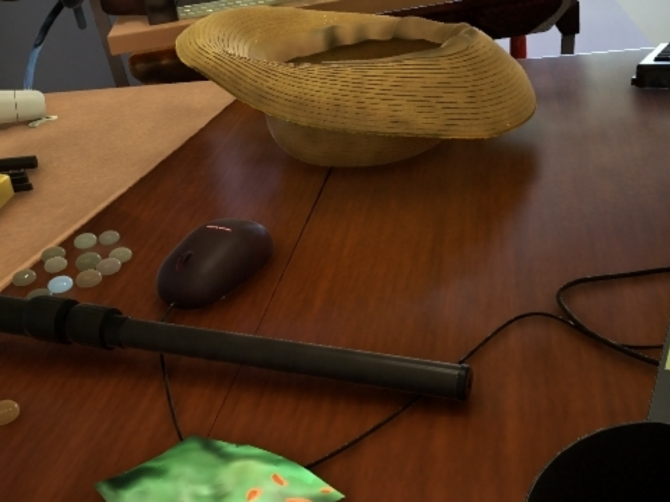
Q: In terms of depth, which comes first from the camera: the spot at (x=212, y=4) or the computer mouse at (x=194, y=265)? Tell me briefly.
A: The computer mouse at (x=194, y=265) is nearer.
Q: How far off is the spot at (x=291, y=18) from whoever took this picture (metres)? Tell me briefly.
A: 0.880 metres, roughly.
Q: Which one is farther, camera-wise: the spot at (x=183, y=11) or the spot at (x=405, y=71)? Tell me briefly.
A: The spot at (x=183, y=11) sits farther back.
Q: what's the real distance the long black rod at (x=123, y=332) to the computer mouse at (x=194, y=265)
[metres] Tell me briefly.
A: Approximately 0.083 metres.
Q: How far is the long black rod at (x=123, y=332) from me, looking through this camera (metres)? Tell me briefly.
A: 0.538 metres.
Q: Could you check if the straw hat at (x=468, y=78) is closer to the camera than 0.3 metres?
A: No
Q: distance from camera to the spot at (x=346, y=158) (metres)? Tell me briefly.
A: About 0.774 metres.
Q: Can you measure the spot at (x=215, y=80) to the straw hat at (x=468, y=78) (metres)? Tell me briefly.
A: I'd say 0.204 metres.
